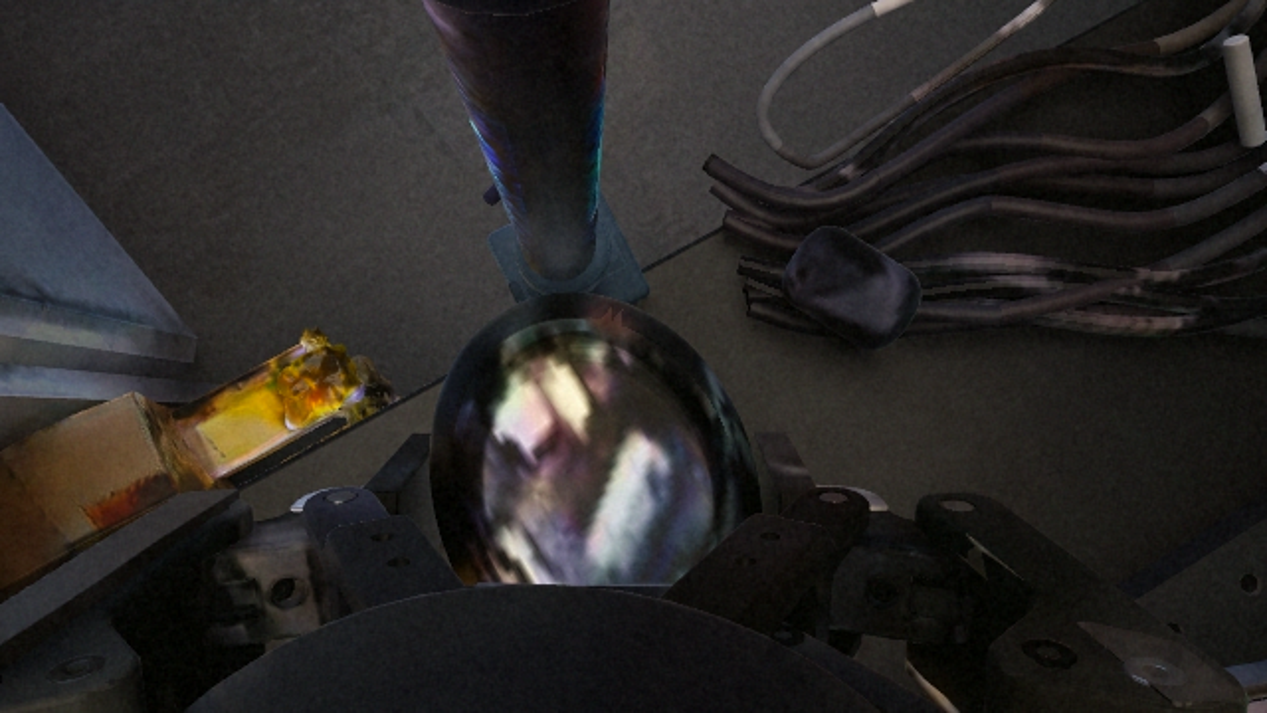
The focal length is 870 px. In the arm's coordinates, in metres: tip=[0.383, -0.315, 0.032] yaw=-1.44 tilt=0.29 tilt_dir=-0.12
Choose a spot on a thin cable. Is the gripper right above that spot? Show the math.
Thin cable: pixel (779, 145)
Going straight down, the gripper lands at: (594, 461)
Gap right in the image ≈ 0.052 m
Gap up in the image ≈ 0.088 m
Image right, in the arm's axes = (cos(yaw), sin(yaw)) = (cos(-1.44), sin(-1.44)) = (0.130, -0.991)
Image up, in the arm's axes = (-sin(yaw), cos(yaw)) = (0.991, 0.130)
Move = gap right * image right + gap up * image up = 0.052 * (0.130, -0.991) + 0.088 * (0.991, 0.130) = (0.094, -0.040) m
Target = tip + move = (0.383, -0.315) + (0.094, -0.040) = (0.477, -0.355) m
Length of the move = sqrt(0.094^2 + (-0.040)^2) = 0.102 m
Lined up (within 0.02 m)? 0.102 >= 0.02, so no
